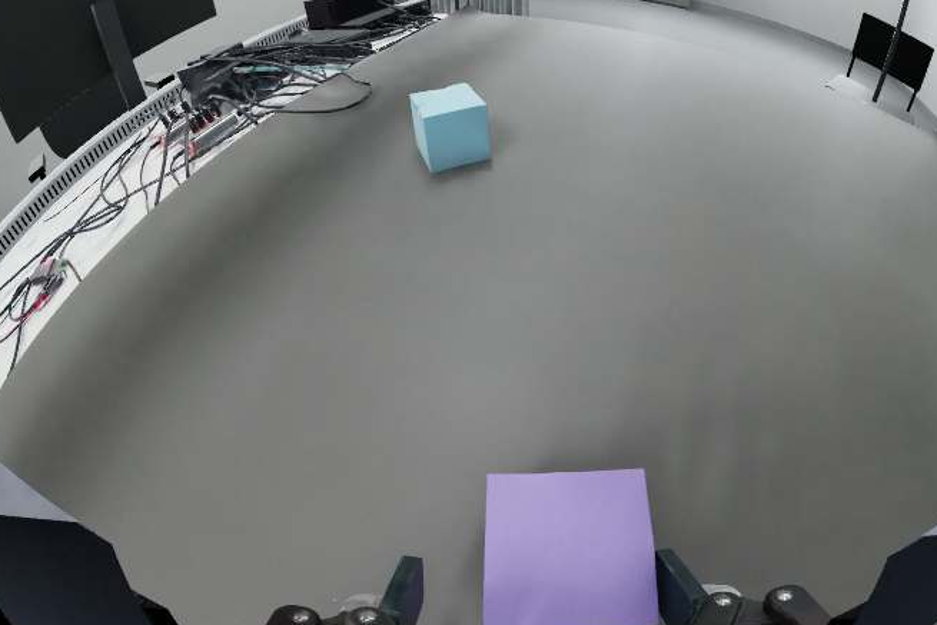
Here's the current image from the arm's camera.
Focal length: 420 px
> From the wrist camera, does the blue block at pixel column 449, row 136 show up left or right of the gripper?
left
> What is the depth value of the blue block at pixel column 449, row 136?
36.2 centimetres
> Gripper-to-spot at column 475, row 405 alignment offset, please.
left 3.0 centimetres, up 5.2 centimetres
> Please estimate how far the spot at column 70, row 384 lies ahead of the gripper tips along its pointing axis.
7.2 centimetres
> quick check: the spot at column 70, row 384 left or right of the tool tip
left
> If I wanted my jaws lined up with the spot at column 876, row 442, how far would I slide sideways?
right 22.8 centimetres
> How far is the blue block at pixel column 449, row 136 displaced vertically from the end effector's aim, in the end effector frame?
up 26.4 centimetres
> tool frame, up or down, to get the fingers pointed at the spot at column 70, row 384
up
